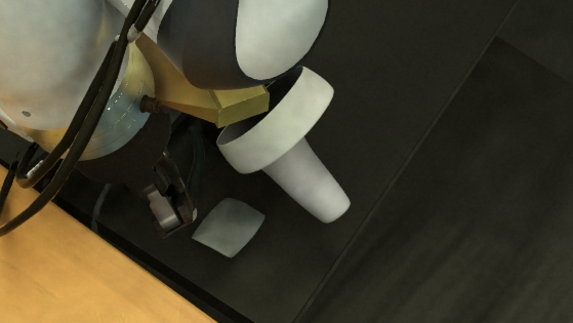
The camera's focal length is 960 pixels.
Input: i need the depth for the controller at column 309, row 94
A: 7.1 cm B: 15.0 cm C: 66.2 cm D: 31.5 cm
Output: C
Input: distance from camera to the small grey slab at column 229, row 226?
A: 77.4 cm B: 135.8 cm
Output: A
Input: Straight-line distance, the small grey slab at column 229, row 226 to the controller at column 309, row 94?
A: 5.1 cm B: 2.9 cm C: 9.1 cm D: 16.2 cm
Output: D
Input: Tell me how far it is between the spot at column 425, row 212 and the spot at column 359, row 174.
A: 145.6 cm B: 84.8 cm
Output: B
